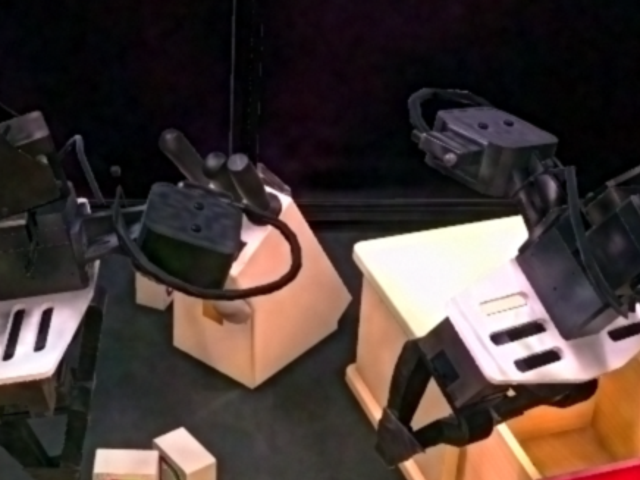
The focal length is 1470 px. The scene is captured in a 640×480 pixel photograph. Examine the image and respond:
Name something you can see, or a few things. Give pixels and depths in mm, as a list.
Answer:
- small white block (132, 471): 853 mm

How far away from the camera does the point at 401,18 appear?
108.3cm

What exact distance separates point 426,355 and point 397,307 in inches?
8.30

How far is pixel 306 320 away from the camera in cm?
99.9

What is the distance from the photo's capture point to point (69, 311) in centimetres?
70.4

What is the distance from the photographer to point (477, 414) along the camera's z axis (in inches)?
26.19

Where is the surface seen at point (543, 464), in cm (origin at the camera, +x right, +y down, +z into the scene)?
(13.9, 14.0, 90.9)

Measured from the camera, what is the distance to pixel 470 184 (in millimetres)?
682

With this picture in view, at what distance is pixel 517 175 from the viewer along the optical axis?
2.221 feet

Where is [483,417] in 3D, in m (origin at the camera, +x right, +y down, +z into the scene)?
(0.075, 0.081, 0.667)

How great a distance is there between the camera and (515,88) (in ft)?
3.69

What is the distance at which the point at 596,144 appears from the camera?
1.16m

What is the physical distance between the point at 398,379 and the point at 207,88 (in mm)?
466
